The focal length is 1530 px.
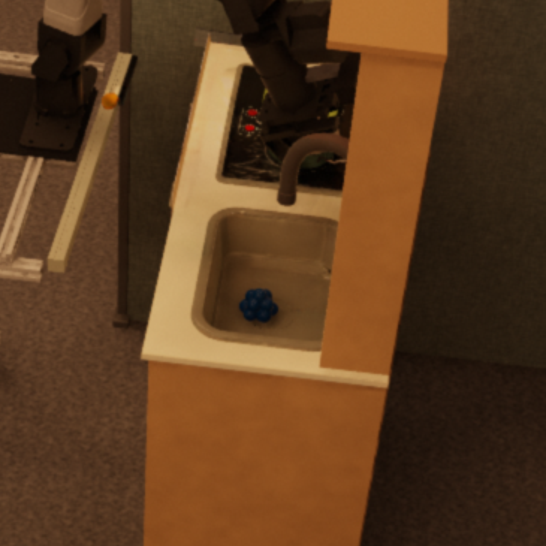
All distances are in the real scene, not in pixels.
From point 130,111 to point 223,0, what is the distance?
2.099 ft

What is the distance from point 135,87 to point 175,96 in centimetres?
6.4

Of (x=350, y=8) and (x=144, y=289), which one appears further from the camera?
(x=144, y=289)

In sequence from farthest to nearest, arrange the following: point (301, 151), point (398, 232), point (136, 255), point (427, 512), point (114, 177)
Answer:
point (114, 177) > point (136, 255) > point (427, 512) > point (301, 151) > point (398, 232)

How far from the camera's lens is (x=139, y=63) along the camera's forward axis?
2.36 meters

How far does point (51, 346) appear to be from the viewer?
2.65 metres

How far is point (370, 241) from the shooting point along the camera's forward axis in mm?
1606

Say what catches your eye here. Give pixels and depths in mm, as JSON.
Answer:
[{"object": "blue berries", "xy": [258, 310], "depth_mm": 1860}]

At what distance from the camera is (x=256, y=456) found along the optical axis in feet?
6.02

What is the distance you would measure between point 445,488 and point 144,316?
2.032 feet

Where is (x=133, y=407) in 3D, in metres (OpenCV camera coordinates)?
(-0.232, 0.225, 2.548)

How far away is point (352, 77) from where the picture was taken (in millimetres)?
1834

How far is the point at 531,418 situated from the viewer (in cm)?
260.0

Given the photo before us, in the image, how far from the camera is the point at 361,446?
5.925ft

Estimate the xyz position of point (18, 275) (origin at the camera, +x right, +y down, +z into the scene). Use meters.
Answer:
(-0.307, 0.004, 1.856)

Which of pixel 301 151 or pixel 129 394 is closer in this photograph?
pixel 301 151

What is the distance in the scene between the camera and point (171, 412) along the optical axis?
5.895ft

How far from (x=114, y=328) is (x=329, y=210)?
83.8 cm
